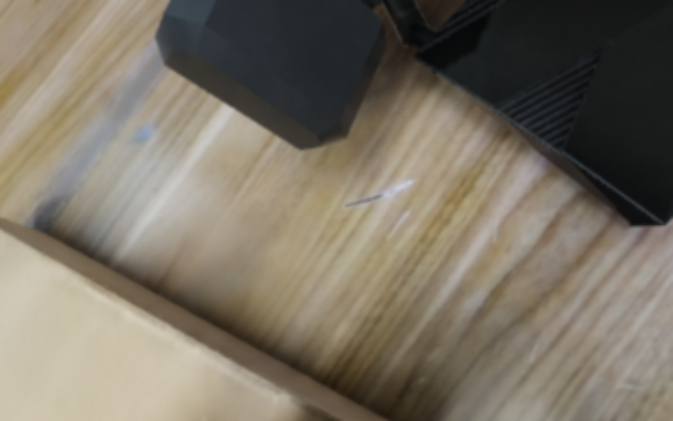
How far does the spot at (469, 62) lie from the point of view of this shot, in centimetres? Close to 20.2 centimetres.
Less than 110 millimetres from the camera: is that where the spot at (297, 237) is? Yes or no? no
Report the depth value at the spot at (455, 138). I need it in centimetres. The spot at (455, 138) sits about 22.7 centimetres away.
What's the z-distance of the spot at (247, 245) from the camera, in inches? It's roughly 9.1 inches from the lens.
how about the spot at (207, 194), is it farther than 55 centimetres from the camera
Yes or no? no
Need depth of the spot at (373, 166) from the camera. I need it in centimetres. Roughly 23.2 centimetres.
